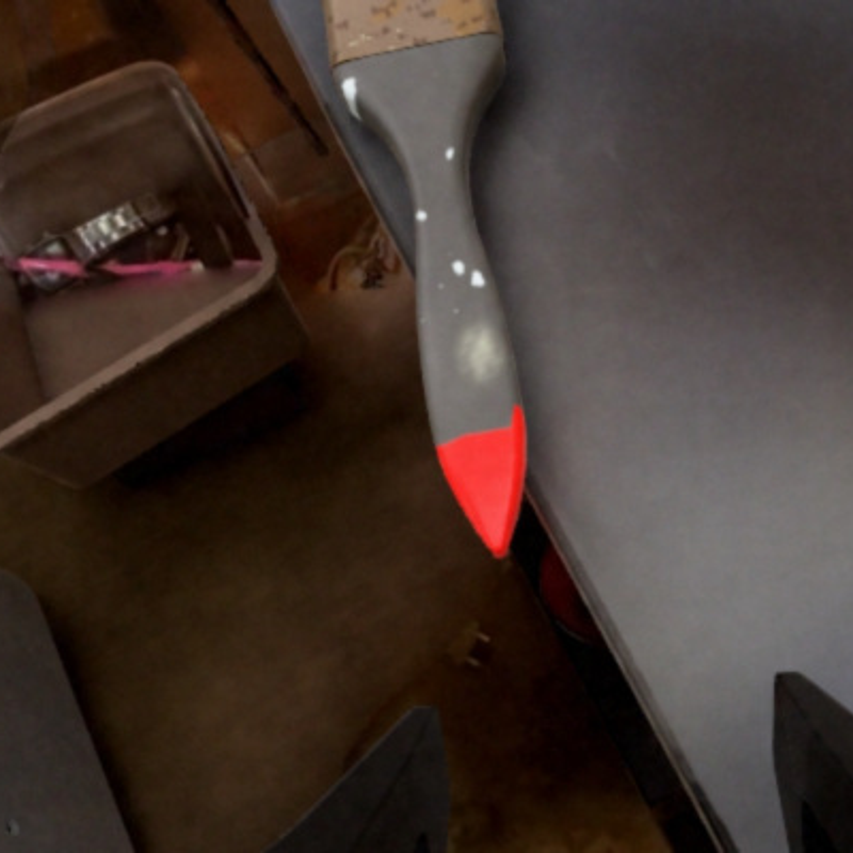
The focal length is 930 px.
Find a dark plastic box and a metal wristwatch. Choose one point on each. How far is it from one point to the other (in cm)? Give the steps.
Dark plastic box: at (56, 404), depth ~ 51.3 cm
Metal wristwatch: at (69, 256), depth ~ 65.4 cm
Difference in the image plane ~ 12.4 cm
Depth difference = 65.4 - 51.3 = 14.1 cm
Straight-line distance = sqrt(difference in the image plane**2 + depth difference**2) = sqrt(12.4**2 + 14.1**2) = 18.8 cm
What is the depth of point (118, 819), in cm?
55.5
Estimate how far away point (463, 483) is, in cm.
17.0
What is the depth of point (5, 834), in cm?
44.7
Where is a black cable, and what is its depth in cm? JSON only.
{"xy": [224, 15], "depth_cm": 34.1}
